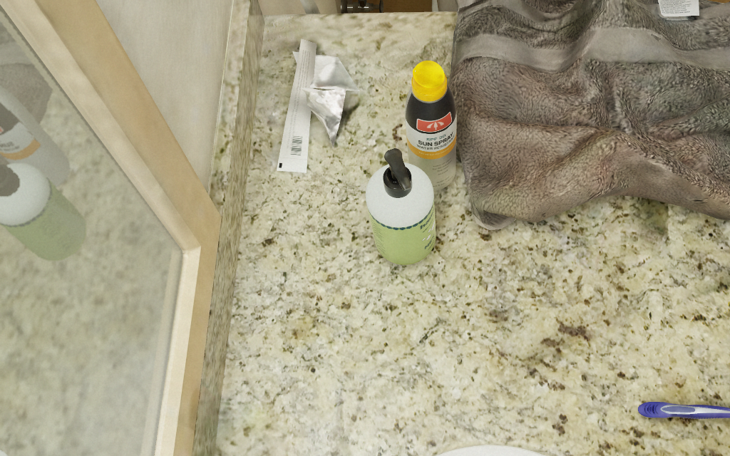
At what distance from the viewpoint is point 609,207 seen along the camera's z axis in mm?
934

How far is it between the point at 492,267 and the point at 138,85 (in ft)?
1.43

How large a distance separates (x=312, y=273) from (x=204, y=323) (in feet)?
0.50

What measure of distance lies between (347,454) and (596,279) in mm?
314

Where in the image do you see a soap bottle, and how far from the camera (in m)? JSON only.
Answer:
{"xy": [392, 217], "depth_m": 0.822}

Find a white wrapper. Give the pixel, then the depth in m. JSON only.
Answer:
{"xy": [297, 148], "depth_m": 0.993}

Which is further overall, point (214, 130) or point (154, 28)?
point (214, 130)

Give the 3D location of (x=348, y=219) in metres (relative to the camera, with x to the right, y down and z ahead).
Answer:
(-0.019, -0.009, 0.957)

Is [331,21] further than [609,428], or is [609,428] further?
[331,21]

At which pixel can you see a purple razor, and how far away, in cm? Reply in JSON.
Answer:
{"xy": [652, 412], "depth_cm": 83.3}

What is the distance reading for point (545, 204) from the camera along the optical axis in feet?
2.92

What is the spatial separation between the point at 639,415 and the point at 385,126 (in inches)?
16.51

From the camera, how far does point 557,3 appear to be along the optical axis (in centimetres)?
104.7

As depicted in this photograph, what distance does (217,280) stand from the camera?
0.87 metres

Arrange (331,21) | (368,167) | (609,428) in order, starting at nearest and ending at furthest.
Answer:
(609,428) → (368,167) → (331,21)

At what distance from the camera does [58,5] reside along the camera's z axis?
0.51 meters

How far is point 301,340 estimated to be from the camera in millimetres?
904

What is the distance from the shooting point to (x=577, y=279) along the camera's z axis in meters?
0.90

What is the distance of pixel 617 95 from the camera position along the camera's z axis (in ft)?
3.12

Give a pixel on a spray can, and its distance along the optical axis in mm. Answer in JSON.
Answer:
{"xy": [433, 102], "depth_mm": 810}

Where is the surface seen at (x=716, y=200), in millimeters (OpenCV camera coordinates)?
(354, -28, 866)
